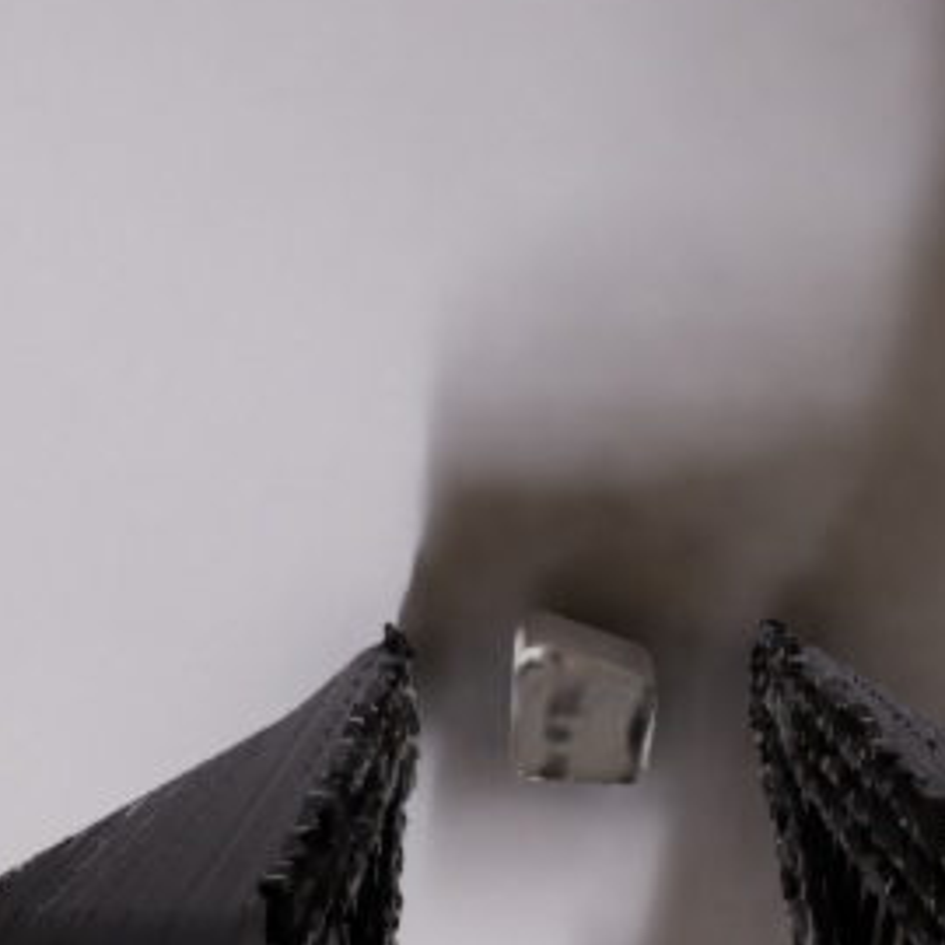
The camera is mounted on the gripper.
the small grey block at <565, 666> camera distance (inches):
6
